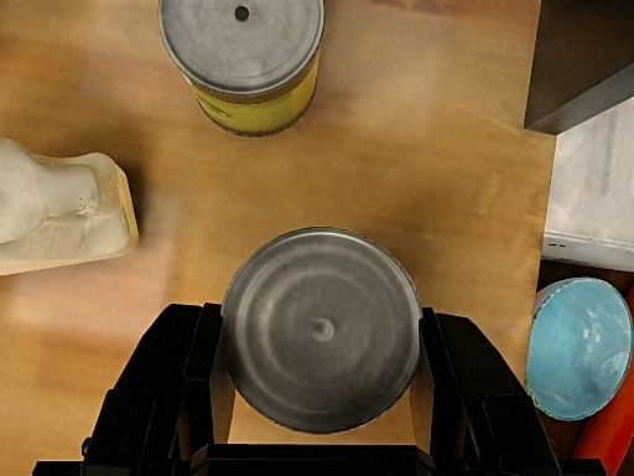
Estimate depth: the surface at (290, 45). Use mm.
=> 175
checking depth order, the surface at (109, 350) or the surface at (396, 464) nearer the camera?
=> surface at (396, 464)
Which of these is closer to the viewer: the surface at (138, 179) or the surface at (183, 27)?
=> surface at (183, 27)
